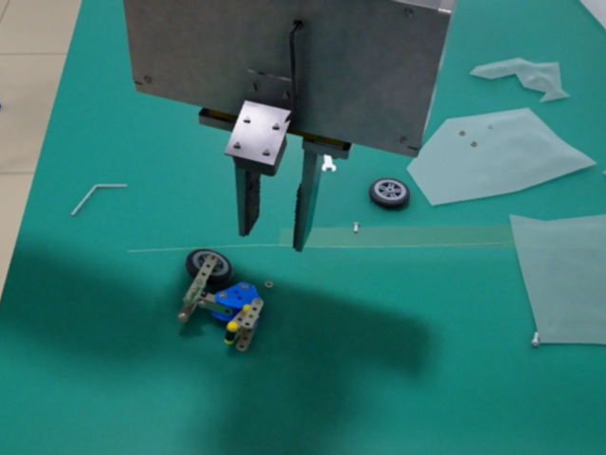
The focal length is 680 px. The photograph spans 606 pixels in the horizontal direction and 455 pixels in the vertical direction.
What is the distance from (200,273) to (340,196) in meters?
0.159

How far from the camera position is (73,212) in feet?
1.780

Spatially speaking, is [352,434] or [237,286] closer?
[352,434]

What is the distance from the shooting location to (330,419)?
42.3 centimetres

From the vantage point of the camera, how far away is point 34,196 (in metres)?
0.557

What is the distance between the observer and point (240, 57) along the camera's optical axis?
350mm

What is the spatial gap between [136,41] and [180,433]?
0.754 feet

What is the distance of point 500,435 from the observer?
42.2 cm

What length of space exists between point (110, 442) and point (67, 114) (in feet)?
1.160

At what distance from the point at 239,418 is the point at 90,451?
0.292ft

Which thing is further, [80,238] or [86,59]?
[86,59]

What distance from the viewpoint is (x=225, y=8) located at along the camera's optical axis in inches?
13.13

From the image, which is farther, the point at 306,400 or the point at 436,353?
the point at 436,353

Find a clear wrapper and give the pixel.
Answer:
(544, 81)

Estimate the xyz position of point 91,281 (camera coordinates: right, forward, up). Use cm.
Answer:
(-15.4, 49.5, -3.9)

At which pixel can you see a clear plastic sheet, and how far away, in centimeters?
[450,163], 62.1 centimeters

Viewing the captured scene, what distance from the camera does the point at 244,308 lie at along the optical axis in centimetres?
45.6

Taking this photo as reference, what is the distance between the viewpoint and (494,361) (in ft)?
1.519

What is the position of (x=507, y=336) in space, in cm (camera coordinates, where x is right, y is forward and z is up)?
(14.5, 48.0, -7.7)
